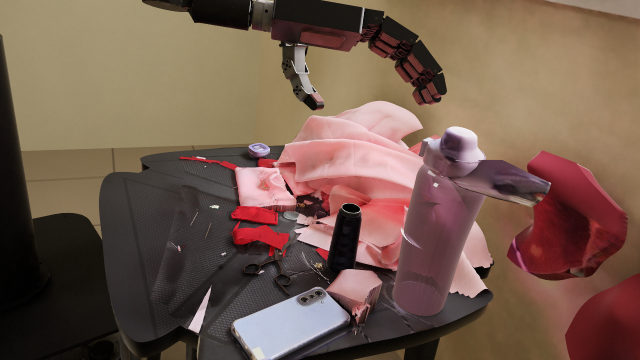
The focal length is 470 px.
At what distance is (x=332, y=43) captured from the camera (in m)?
0.73

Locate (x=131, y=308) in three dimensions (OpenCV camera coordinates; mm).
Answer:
(-281, 192, 696)

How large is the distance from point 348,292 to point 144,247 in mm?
371

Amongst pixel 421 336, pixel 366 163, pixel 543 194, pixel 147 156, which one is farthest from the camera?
pixel 147 156

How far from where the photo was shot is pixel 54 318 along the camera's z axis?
101.8cm

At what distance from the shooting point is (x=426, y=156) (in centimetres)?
70.1

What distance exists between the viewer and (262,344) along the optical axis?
654 millimetres

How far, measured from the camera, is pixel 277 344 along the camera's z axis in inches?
25.89

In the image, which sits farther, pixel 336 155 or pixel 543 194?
pixel 336 155

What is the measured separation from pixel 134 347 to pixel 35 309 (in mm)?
530

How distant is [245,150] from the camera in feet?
4.14

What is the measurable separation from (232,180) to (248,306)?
42.7 cm

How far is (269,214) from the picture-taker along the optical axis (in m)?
0.97

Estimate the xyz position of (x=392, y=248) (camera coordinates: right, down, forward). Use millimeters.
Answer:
(133, 125, 852)

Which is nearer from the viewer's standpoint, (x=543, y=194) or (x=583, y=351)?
(x=543, y=194)

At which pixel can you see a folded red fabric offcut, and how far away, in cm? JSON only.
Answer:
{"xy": [249, 236], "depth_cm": 86.0}

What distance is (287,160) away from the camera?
1153mm

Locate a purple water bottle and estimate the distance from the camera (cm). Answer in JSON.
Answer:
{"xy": [426, 258], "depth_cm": 72.2}

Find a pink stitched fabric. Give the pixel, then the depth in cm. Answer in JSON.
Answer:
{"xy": [255, 194], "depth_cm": 102.3}

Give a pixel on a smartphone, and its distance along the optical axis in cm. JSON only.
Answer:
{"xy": [280, 323], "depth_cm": 69.5}

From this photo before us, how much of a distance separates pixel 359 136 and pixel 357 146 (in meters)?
0.05

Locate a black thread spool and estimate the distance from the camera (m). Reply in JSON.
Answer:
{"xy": [340, 241], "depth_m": 0.798}
